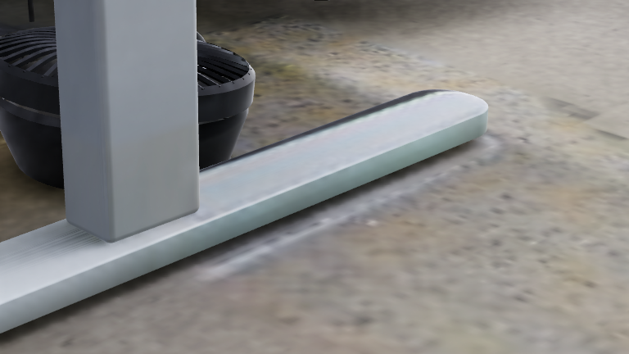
(1) camera to the spot at pixel [581, 315] distance pls
Solution: The depth is 99.1 cm.
(2) Could you check if the spot at pixel [228, 91] is closer to the camera than 60 cm? Write 1 for yes and 0 for no.
Solution: 0
(3) Estimate how far from the lens the spot at pixel [451, 14] is.
Solution: About 159.6 cm from the camera.
(4) Estimate how far the spot at pixel [297, 128] lies from the spot at pixel [228, 91] in the physical scene.
Solution: About 14.6 cm, straight-line.
